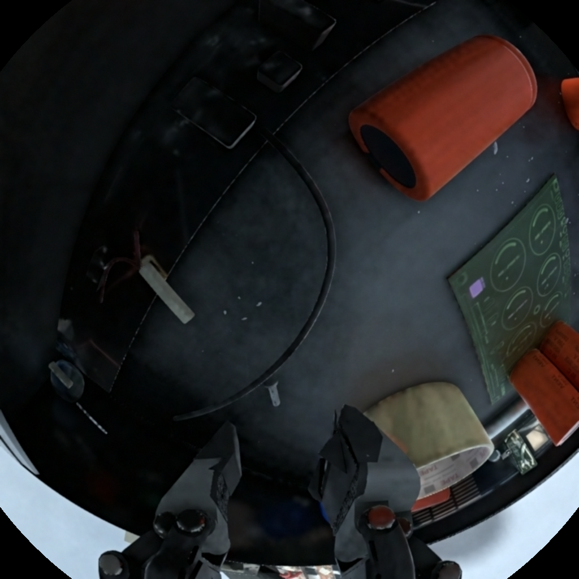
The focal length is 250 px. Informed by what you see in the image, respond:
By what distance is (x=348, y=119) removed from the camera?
2.93 inches

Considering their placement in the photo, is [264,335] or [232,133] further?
[264,335]

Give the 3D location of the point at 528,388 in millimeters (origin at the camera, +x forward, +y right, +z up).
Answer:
(108, 169, -70)

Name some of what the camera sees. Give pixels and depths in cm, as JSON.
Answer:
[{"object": "green circuit board", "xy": [527, 258], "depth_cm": 9.3}]

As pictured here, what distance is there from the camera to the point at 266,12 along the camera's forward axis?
0.140ft

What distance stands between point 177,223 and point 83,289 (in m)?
0.07

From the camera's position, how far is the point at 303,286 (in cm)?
10.3

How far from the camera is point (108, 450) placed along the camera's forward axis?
0.376 feet

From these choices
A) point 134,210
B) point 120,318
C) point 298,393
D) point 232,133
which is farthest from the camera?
point 298,393

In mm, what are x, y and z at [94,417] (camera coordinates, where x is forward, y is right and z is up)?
(124, -141, -93)

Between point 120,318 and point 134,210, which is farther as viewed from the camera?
point 120,318

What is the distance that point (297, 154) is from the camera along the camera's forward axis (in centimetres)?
8.1

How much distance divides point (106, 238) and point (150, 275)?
33 mm

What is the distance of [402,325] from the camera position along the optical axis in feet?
0.36

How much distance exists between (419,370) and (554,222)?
0.411 ft

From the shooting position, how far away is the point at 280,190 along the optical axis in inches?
3.40

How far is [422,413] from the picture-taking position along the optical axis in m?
0.11

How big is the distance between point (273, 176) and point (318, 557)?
29.3cm
